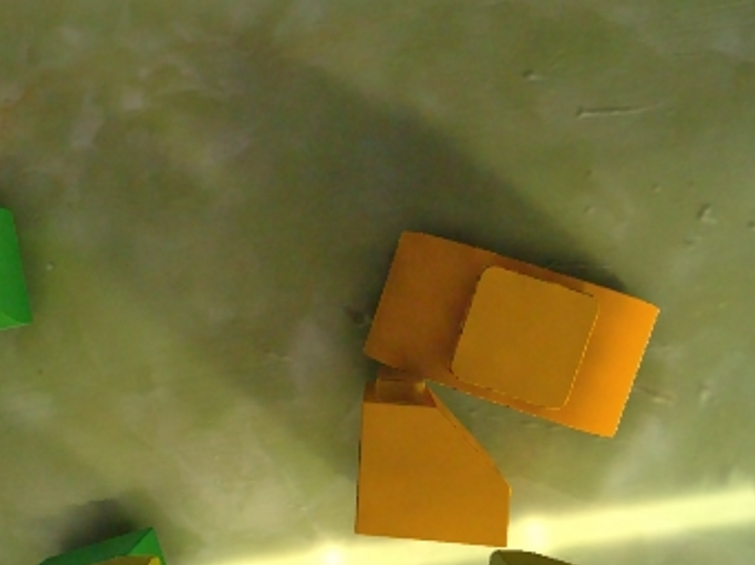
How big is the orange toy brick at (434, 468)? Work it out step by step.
Physical size ~ 3.1 cm
Edge pixels: (430, 540), (439, 399)
Apparent size = sqrt((439 - 430)**2 + (540 - 399)**2) = 141 px
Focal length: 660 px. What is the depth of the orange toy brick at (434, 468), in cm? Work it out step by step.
Depth = focal length * physical size / apparent size = 660 * 3.1 / 141 = 14.5 cm
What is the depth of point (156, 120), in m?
0.176
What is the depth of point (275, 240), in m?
0.174
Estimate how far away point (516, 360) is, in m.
0.145
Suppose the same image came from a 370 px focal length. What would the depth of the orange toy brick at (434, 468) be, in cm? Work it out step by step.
Depth = focal length * physical size / apparent size = 370 * 3.1 / 141 = 8.1 cm
